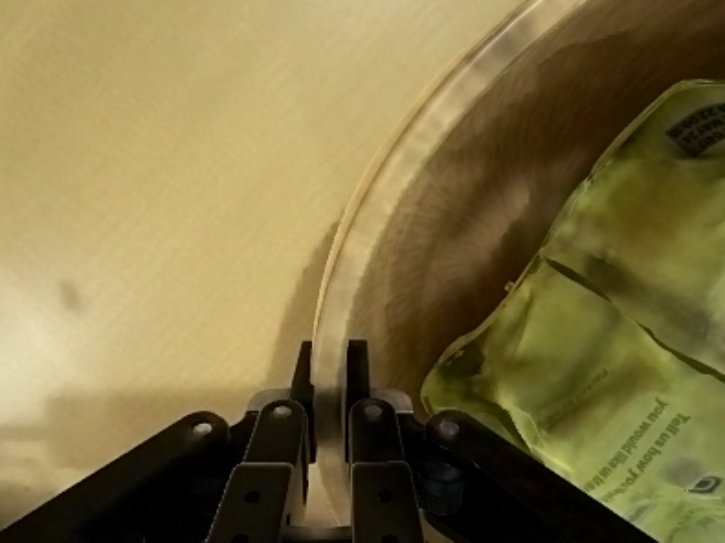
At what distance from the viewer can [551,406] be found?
0.18 metres

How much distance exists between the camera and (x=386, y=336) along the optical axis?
0.21 m

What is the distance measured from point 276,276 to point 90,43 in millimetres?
145

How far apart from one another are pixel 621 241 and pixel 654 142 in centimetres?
4.5

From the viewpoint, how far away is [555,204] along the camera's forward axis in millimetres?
243

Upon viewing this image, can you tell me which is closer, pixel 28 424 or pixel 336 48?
pixel 336 48

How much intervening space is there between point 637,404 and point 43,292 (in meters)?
0.29

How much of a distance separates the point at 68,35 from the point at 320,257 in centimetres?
16.1

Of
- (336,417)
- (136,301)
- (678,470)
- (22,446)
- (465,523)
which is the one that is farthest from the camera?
(22,446)

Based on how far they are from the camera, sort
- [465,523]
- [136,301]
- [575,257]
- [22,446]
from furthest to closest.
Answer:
1. [22,446]
2. [136,301]
3. [575,257]
4. [465,523]

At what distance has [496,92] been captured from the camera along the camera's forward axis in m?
0.17

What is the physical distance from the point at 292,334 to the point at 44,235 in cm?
14.4

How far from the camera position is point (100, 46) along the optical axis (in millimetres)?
195

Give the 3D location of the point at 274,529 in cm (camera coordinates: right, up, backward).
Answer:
(-1.5, -4.4, -7.3)

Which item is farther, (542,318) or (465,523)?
(542,318)

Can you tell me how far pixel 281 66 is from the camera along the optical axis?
20.9cm

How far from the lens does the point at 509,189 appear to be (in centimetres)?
23.6

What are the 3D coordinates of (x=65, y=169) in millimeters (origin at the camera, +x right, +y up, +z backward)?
(-151, 52, -211)

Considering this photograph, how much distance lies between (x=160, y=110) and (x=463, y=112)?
169 mm

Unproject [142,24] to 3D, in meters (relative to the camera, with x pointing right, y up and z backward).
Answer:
(-0.104, 0.117, -0.194)

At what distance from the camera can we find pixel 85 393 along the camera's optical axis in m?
0.26

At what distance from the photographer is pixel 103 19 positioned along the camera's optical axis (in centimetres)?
19.1

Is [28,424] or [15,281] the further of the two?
[28,424]
